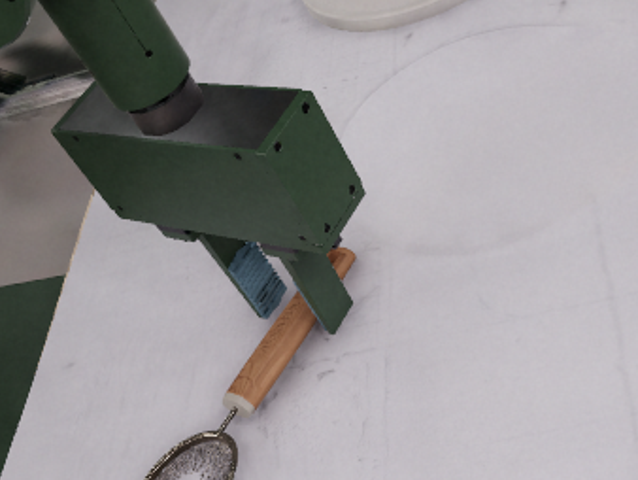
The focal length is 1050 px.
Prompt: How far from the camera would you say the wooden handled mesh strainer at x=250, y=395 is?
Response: Looks like 589 mm.

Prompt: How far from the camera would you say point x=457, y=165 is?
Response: Looks like 672 mm.

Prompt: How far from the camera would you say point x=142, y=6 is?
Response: Looks like 475 mm.

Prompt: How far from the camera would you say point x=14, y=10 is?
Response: Looks like 384 mm.

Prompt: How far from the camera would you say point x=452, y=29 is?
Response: Looks like 777 mm.

